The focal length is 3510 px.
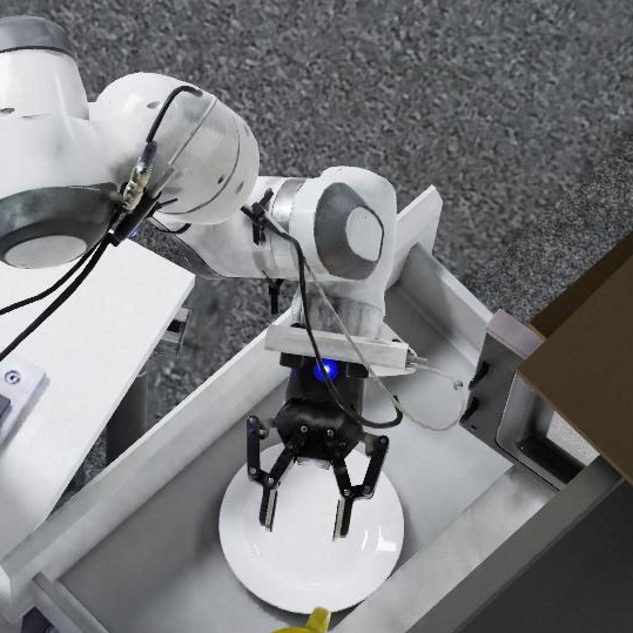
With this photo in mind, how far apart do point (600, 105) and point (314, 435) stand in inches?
54.76

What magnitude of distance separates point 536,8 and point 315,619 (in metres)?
1.569

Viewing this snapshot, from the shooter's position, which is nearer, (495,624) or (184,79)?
(495,624)

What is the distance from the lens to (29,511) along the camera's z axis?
3516 millimetres

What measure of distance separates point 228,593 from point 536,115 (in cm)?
121.0

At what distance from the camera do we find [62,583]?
354.1 cm

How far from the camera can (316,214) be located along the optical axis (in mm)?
3212

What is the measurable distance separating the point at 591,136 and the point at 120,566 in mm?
1245

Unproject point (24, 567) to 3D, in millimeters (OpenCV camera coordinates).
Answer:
(-285, 245, 3420)

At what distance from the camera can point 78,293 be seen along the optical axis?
3.619 meters

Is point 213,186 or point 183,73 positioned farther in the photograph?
point 183,73

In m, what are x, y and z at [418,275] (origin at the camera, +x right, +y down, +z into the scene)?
(0.106, -0.043, 3.657)

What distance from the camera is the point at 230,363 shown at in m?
3.501

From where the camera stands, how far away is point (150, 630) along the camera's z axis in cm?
352.7

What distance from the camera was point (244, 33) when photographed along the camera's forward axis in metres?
4.584

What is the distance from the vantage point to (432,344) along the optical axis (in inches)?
144.32

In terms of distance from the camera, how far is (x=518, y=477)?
3402mm

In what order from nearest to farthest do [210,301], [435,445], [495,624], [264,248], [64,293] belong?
[495,624] < [64,293] < [264,248] < [435,445] < [210,301]

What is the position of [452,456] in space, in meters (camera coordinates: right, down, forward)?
(0.140, 0.144, 3.618)

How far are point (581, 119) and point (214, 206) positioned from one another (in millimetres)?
1609

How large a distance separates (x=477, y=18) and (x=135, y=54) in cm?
45.2

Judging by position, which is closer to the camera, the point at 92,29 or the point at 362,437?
the point at 362,437

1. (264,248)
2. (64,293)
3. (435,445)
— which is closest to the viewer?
(64,293)
